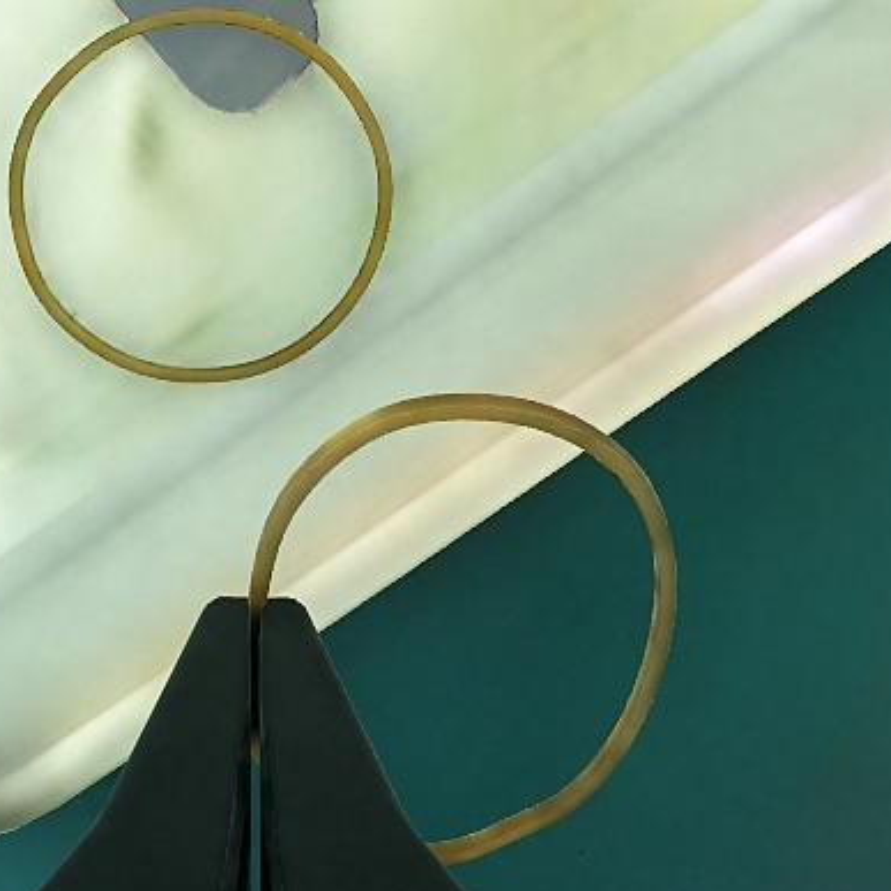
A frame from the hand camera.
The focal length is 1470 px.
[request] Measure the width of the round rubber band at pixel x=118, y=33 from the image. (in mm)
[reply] About 45mm.
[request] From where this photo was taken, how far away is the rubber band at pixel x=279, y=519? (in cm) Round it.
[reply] It's roughly 11cm from the lens.
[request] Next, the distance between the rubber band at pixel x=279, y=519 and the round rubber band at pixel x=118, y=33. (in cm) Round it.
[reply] Approximately 8cm.
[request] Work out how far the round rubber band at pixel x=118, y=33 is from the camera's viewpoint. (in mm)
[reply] It's roughly 167mm from the lens.
